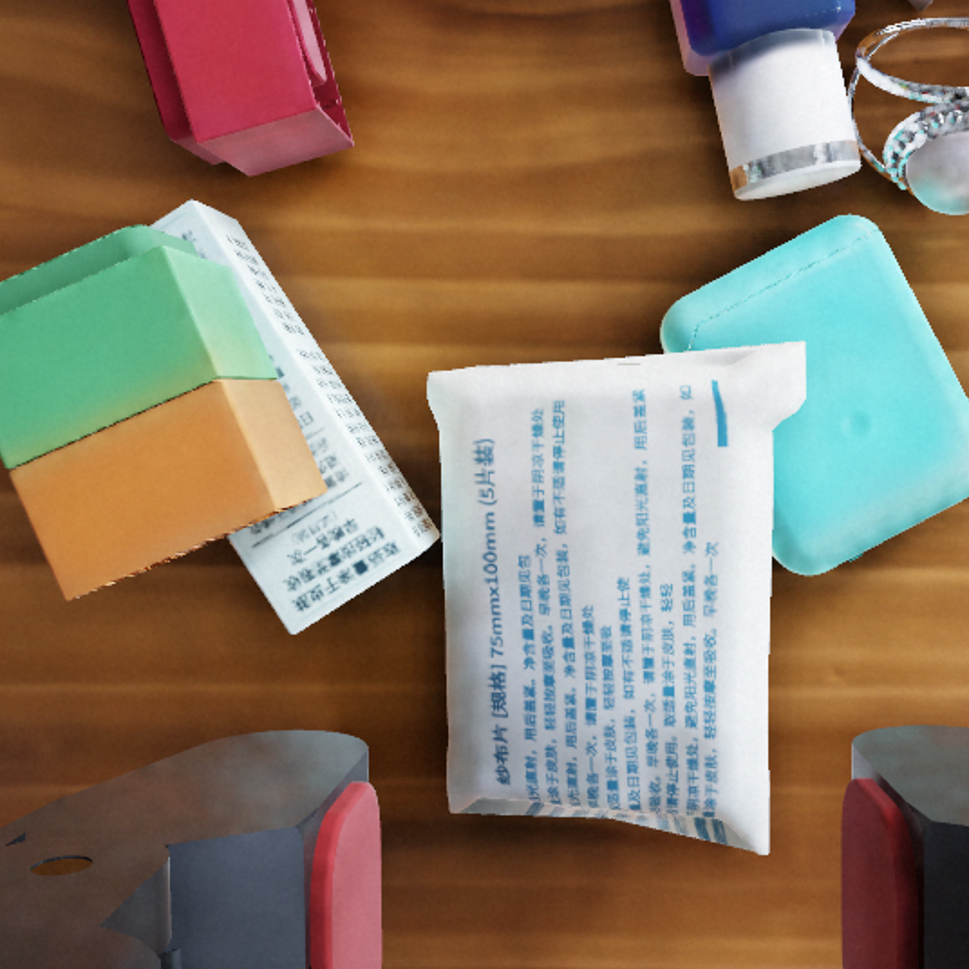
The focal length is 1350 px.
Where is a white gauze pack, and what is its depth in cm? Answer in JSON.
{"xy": [563, 631], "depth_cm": 21.1}
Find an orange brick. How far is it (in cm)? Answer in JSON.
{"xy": [118, 526], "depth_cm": 17.9}
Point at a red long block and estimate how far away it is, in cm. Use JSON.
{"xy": [216, 33], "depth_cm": 20.1}
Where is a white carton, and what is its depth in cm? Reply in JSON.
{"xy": [371, 508], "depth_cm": 21.0}
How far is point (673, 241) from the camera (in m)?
0.233
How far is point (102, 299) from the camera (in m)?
0.178
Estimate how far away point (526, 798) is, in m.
0.218
